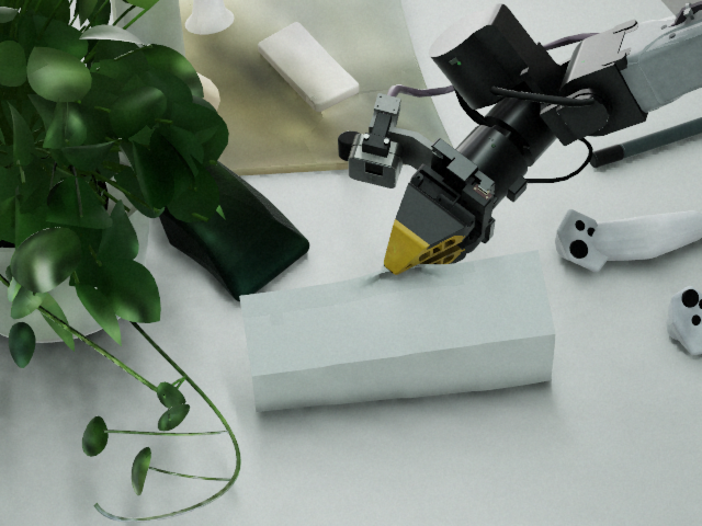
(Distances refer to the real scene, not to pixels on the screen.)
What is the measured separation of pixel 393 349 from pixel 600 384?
0.19 metres

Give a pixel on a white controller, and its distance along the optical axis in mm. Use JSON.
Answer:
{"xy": [586, 242], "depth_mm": 1931}

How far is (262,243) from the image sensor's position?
1.94 meters

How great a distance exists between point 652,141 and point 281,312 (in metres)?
0.49

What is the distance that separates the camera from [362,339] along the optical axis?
5.740ft

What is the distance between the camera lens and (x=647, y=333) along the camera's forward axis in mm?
1866

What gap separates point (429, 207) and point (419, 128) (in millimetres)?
362

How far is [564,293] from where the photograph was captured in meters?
1.92

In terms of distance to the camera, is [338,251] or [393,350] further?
[338,251]

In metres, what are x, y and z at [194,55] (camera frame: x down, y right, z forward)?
(-0.211, -0.158, 2.239)

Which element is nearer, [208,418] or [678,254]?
[208,418]

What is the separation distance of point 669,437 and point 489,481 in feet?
0.50

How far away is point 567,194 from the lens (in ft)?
6.67

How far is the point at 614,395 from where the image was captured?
1804 millimetres

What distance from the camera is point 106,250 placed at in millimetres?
1755

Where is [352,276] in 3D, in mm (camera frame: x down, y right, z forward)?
(12, 1, 1945)

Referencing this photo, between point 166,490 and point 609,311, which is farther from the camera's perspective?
point 609,311

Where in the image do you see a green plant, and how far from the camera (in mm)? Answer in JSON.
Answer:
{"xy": [66, 180], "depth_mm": 1729}

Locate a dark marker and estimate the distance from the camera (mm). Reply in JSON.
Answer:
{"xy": [608, 157], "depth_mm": 2057}

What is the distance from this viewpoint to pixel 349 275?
194.6cm
